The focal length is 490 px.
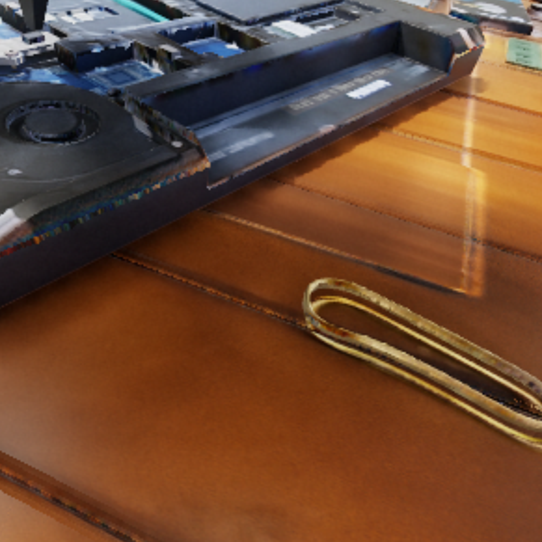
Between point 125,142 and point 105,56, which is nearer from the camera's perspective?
point 125,142

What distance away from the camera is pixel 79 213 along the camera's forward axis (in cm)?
15.0

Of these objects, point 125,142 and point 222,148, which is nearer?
point 125,142

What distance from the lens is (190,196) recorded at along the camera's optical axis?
0.616ft

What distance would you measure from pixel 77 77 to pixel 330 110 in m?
0.128

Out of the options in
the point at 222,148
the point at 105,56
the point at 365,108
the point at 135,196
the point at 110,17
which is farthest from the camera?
the point at 110,17

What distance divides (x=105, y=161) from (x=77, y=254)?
1.43 inches

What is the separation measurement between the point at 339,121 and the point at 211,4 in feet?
0.397

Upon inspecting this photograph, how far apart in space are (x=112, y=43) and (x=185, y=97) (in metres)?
0.063

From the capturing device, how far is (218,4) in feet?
0.990

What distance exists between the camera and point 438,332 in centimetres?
16.5

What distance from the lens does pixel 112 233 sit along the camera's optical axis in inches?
6.48

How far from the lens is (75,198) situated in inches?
5.89

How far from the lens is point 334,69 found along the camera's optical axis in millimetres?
299

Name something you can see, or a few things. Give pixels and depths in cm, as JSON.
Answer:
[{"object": "hard drive", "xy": [501, 8], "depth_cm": 48.7}, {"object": "open black laptop", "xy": [226, 73], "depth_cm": 22.8}]

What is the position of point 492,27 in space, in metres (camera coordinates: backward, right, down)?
(-0.461, 0.187, -0.215)

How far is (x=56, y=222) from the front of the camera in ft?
0.474

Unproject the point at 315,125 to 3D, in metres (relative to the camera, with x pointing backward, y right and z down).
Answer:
(-0.247, 0.019, -0.072)
